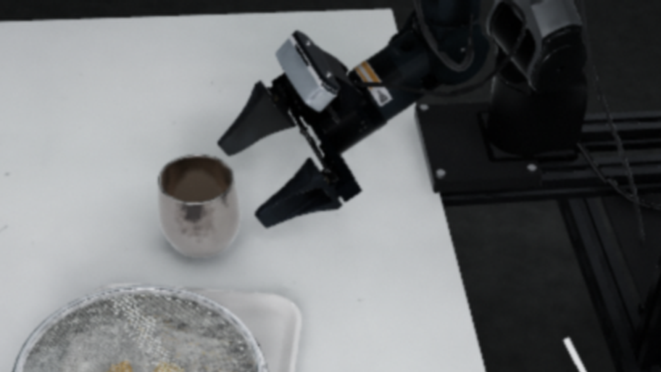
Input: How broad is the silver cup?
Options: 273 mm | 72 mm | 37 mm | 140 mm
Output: 72 mm
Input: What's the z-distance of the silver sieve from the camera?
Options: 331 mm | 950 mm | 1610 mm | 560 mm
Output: 950 mm
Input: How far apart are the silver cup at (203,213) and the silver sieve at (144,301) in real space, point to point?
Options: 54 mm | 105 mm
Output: 105 mm
